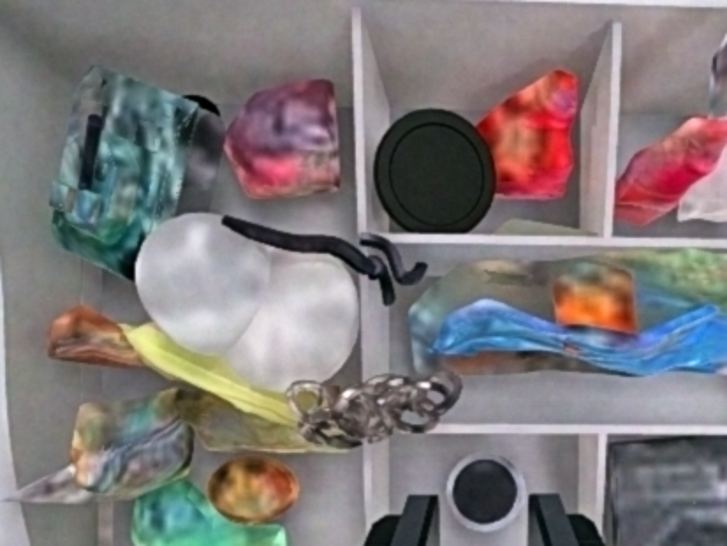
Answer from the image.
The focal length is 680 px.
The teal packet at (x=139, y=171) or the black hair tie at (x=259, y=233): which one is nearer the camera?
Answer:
Looks like the black hair tie.
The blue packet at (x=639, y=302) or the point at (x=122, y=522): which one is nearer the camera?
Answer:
Looks like the blue packet at (x=639, y=302).
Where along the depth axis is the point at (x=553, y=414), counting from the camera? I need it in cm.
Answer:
Approximately 19.0 cm.
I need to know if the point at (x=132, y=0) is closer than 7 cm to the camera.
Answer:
no
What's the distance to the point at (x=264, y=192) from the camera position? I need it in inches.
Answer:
It's roughly 8.0 in from the lens.
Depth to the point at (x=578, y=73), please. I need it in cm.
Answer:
The depth is 18.6 cm.
